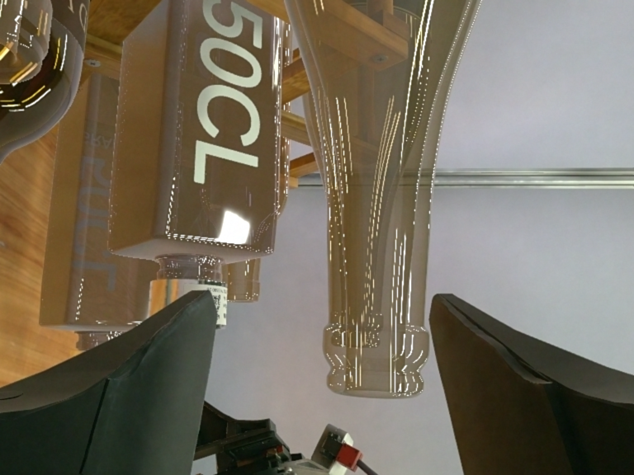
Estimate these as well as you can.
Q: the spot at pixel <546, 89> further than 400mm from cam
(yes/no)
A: yes
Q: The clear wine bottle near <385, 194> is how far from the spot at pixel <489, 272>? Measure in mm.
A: 837mm
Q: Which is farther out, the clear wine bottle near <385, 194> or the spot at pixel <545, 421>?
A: the clear wine bottle near <385, 194>
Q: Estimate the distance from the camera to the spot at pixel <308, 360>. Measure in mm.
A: 888mm
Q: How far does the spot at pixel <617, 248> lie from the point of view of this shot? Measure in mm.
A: 947mm
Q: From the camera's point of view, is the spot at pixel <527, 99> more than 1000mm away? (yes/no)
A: no
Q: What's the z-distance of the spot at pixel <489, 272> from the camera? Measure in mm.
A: 937mm
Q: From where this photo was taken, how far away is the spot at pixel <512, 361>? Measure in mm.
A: 93mm
